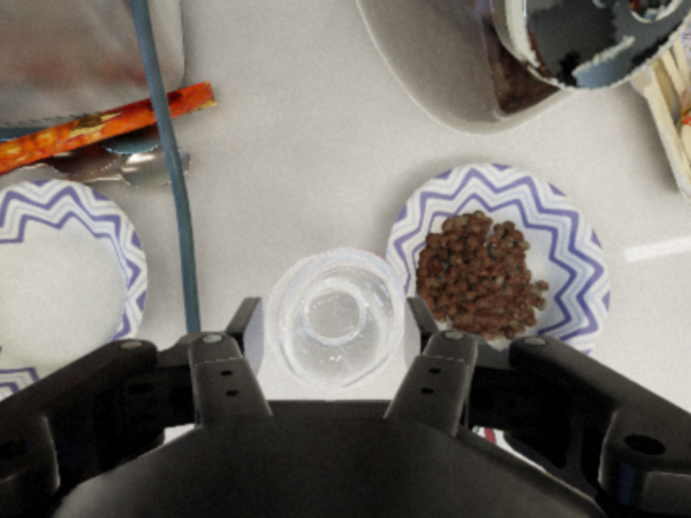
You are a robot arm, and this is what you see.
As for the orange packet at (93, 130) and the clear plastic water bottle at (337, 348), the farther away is the orange packet.
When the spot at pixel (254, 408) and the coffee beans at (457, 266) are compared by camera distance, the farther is the coffee beans at (457, 266).
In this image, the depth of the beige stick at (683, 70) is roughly 42 cm.
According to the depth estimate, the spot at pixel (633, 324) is 39 cm from the camera.
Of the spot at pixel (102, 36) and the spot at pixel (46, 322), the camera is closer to the spot at pixel (102, 36).
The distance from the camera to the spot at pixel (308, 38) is 43 cm.
